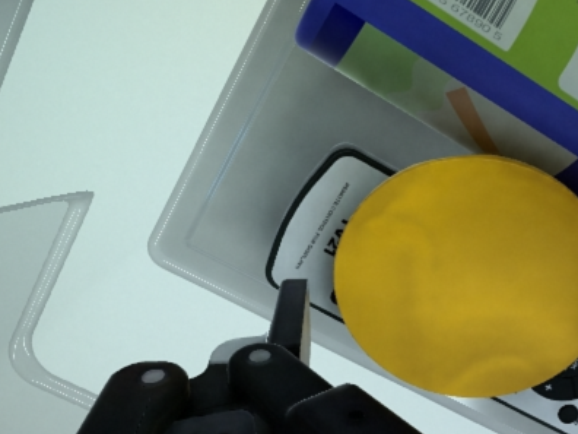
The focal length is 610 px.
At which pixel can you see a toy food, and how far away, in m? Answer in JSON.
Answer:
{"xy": [415, 282], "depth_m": 0.163}

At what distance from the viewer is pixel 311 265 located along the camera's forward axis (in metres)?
0.184

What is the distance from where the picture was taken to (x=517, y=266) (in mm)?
154

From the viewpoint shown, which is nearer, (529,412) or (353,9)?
(353,9)

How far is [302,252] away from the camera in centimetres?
18.3

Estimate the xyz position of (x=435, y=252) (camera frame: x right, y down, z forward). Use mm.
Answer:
(39, 9, 158)

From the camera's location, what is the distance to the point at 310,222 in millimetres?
180

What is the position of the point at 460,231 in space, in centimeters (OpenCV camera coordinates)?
(4.4, 0.4, 15.4)

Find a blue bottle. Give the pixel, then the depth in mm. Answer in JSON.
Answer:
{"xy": [499, 89], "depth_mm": 139}

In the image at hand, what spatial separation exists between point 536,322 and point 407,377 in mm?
40

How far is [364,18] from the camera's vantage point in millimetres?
138

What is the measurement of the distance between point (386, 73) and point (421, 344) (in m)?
0.075

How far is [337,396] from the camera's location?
0.094 metres

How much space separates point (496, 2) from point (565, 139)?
0.036m

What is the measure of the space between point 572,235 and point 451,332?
0.042m

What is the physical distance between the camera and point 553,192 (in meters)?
0.144

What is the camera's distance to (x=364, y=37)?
0.461 ft

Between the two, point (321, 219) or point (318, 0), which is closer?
point (318, 0)

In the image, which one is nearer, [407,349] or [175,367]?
[175,367]
